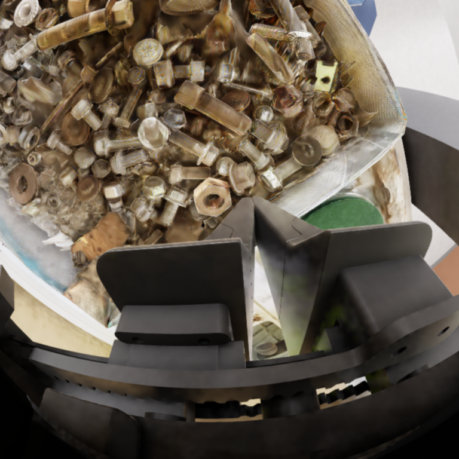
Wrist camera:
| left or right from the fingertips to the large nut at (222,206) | left |
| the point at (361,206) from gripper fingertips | 9.7 centimetres |
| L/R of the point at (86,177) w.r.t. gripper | left |
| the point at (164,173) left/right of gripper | left |
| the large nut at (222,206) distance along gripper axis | 1.3 centimetres |
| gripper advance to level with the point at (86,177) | 1.6 centimetres |
